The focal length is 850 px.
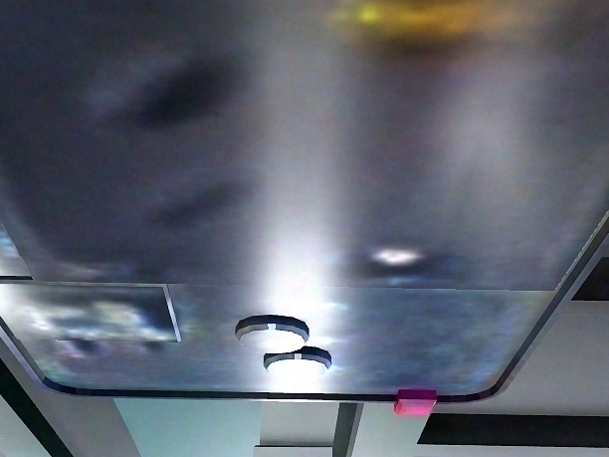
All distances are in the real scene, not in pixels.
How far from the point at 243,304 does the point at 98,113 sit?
1.73 inches

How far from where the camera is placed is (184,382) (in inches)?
5.45

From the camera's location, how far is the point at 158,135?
0.075 metres

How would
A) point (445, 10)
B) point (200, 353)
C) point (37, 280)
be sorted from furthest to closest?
point (200, 353) → point (37, 280) → point (445, 10)

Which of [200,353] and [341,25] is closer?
[341,25]

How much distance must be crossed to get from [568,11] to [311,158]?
2.7cm

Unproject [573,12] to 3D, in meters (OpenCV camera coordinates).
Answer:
(0.019, -0.016, 0.061)

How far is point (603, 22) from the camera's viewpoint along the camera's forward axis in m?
0.062

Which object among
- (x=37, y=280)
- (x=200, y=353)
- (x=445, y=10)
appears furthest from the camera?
(x=200, y=353)

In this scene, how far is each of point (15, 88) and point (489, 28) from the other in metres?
0.038

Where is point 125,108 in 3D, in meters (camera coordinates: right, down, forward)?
(-0.015, -0.010, 0.071)

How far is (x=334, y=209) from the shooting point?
86 mm

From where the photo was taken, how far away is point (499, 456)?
30.0 centimetres

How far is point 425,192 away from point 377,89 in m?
0.017

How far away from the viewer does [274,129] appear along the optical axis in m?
0.074

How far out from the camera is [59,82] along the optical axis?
2.69 inches

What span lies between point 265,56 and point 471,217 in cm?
3.2

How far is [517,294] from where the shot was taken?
107mm

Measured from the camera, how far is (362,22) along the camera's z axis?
0.062 meters

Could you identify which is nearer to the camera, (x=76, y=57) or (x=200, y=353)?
(x=76, y=57)

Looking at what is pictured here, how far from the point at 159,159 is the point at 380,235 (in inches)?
1.02

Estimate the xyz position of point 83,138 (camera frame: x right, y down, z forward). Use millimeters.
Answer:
(-20, -8, 76)
